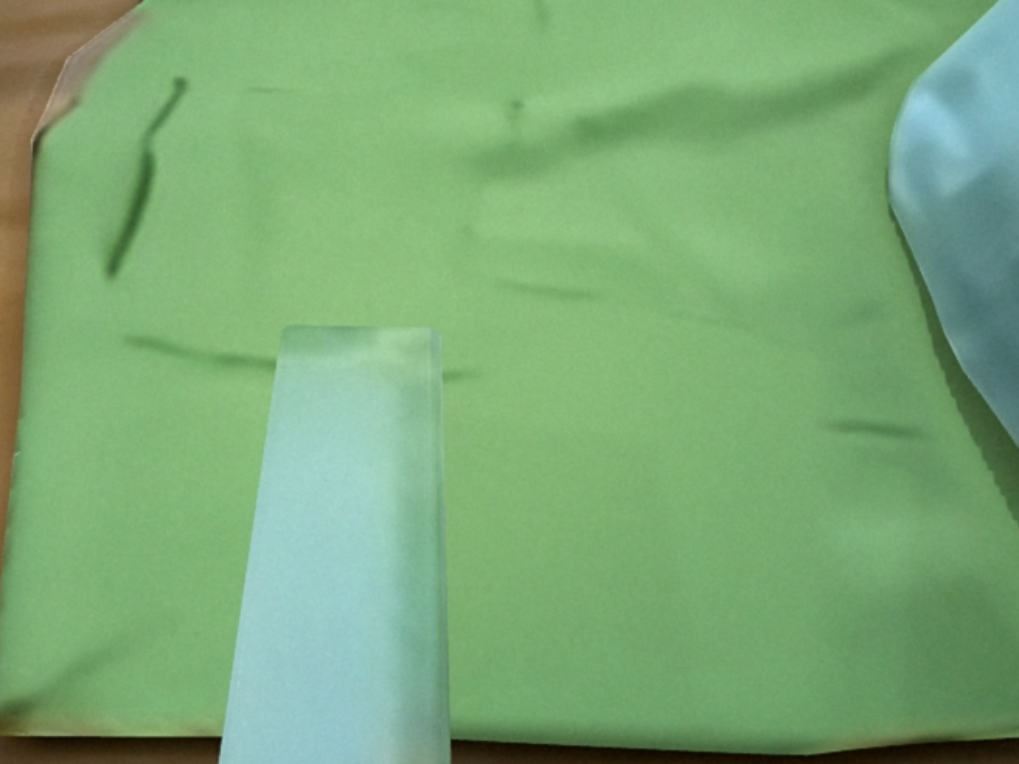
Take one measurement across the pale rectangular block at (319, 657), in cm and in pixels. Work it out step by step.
Actual span ~ 3.1 cm
Endpoints: (234, 657), (448, 657)
Span in the image = 448 - 234 = 214 px
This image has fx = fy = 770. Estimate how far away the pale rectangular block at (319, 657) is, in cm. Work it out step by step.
Distance = focal length * actual span / span in the image = 770 * 3.1 / 214 = 11.2 cm
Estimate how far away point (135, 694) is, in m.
0.132
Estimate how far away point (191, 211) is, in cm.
19.7
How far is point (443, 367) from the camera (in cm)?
17.0
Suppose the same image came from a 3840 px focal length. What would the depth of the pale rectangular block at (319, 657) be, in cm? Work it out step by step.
Distance = focal length * actual span / span in the image = 3840 * 3.1 / 214 = 55.6 cm
